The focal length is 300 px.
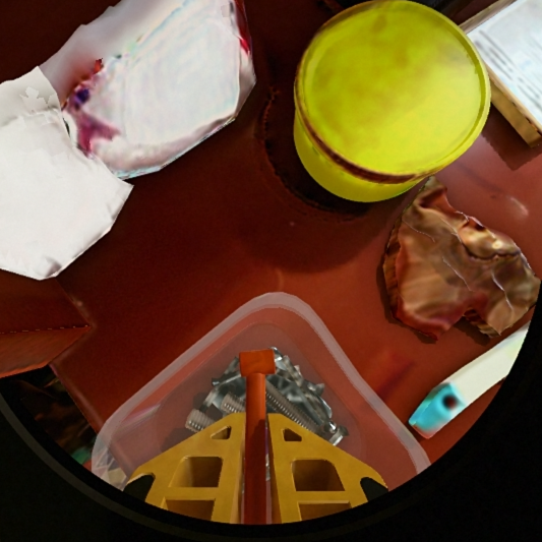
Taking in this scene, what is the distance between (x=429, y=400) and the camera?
0.16m

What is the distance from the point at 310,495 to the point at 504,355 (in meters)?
0.15

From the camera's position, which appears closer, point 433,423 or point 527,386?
point 527,386

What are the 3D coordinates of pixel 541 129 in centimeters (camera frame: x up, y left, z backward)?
(8.0, -15.2, -17.6)

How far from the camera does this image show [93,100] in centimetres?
14.6

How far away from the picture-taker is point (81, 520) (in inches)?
0.51

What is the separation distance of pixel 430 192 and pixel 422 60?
2.61 inches

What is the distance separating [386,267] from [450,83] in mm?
95

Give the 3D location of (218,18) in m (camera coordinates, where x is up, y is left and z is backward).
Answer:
(0.130, 0.027, -0.151)

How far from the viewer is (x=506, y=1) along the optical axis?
0.625 ft

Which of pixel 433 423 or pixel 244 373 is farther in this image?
pixel 433 423

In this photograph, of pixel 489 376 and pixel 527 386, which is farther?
pixel 489 376

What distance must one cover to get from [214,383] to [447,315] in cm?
12.7

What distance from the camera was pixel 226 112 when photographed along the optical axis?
175 millimetres

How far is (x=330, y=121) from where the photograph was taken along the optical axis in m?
0.14

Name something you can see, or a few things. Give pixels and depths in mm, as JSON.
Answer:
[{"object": "tissue pack", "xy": [157, 76], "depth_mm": 152}, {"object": "white brush", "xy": [488, 369], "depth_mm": 162}, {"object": "white tissue paper", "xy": [15, 172], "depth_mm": 136}]

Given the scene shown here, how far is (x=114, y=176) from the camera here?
169mm

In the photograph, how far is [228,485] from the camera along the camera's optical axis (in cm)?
7.0
